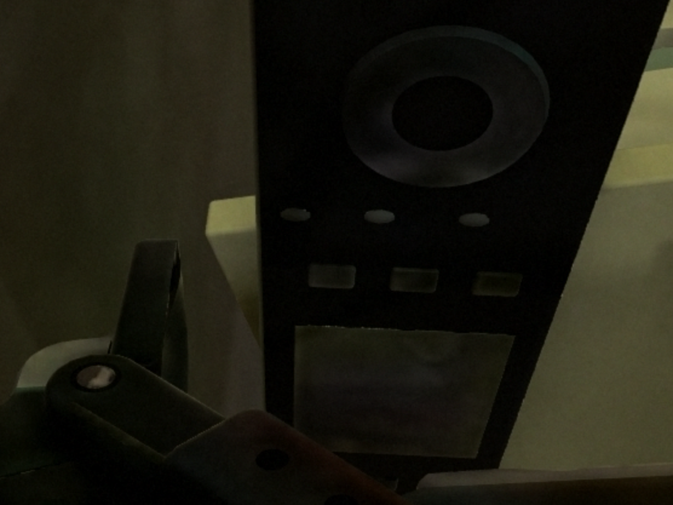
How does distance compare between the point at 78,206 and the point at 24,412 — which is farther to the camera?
the point at 78,206

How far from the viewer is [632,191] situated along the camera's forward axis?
17.6cm

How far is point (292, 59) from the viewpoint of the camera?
0.131 meters

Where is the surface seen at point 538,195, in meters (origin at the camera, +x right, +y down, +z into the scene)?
(0.031, -0.009, 0.151)

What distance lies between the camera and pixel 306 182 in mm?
150

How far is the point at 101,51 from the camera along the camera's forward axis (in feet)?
1.195

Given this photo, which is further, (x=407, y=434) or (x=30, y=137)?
(x=30, y=137)

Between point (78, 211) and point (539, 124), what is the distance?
225 millimetres

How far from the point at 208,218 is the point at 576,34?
8.7cm

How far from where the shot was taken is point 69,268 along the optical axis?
32.0cm

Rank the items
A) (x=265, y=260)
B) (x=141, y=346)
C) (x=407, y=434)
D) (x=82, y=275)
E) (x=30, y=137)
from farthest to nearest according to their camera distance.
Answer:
(x=82, y=275)
(x=30, y=137)
(x=407, y=434)
(x=265, y=260)
(x=141, y=346)

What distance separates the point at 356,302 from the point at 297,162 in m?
0.036

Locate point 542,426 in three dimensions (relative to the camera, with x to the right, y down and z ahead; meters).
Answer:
(0.050, 0.042, 0.240)

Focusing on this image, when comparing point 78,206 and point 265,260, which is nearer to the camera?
point 265,260

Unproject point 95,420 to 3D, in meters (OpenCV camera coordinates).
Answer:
(-0.025, 0.018, 0.101)

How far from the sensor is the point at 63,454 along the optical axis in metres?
0.108

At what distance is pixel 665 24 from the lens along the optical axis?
22.5 centimetres

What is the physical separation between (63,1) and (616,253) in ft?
0.731

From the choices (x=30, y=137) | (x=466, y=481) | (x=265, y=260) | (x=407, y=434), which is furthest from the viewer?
(x=30, y=137)

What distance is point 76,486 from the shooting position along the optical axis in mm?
110

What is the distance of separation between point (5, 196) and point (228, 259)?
0.116m

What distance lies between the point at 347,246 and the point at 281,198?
0.61 inches

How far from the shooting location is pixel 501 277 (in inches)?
6.50
